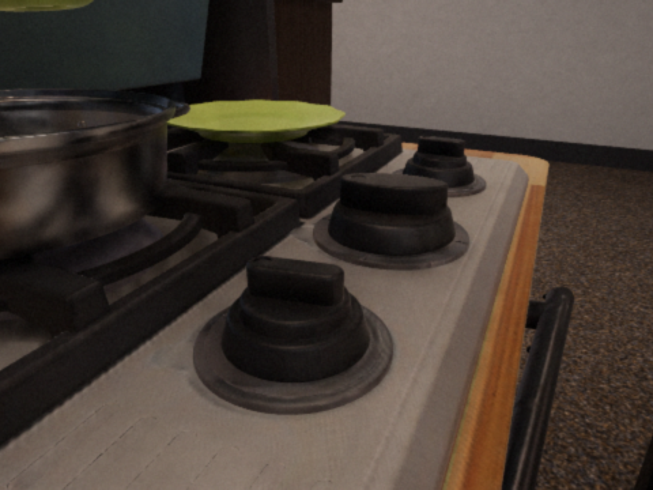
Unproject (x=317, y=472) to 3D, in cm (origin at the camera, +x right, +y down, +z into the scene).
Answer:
(-0.2, 4.1, 9.1)

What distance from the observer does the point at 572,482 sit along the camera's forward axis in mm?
743

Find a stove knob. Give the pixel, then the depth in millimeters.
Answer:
[298,320], 111 millimeters

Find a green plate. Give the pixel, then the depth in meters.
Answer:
(250, 123), 0.277 meters

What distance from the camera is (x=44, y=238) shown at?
12.2 centimetres

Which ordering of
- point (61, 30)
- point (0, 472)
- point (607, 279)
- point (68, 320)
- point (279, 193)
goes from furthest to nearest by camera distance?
point (607, 279) > point (61, 30) > point (279, 193) > point (68, 320) > point (0, 472)

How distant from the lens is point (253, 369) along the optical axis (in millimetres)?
111

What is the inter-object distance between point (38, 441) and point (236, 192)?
4.93 inches

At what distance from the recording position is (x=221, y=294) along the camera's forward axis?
150 mm

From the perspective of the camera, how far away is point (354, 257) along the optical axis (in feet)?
0.557

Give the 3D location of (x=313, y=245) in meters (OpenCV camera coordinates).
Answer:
(-0.005, 0.000, 0.184)

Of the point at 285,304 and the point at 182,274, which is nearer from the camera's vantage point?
the point at 285,304

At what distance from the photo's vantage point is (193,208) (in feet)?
0.564

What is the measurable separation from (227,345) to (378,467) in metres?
0.044

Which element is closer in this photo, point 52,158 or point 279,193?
point 52,158

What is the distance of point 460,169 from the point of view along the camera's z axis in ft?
0.796

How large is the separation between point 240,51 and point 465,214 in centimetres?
23.7

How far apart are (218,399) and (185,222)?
7.3 centimetres

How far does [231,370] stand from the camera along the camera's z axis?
11.4 centimetres
